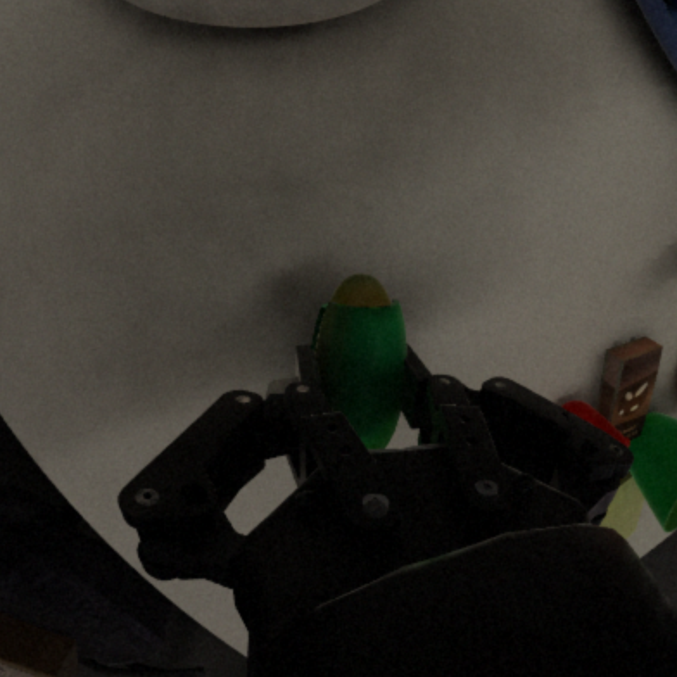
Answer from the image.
Question: Not the pixel distance, the real one: how far is the small printed food box located at (636,385) from the point at (173,12)? In centimeters, please. No need to be exact. Number only.
Answer: 34

Question: The point at (4,209) and the small printed food box located at (636,385): how much farther off is the second one? In centimeters, please. No need to be exact. Number only.
Answer: 8

Question: At what distance from the camera does the point at (437,441) appear? In centimeters, please. No need to be exact. Number only.
Answer: 11

Question: Range to the point at (232,639)? In centimeters, please. No need to be exact. Number only.
Answer: 32

Question: Tell me the distance between the camera and the point at (173,12). In centimeters, please. No need to be exact. Number only.
Answer: 11

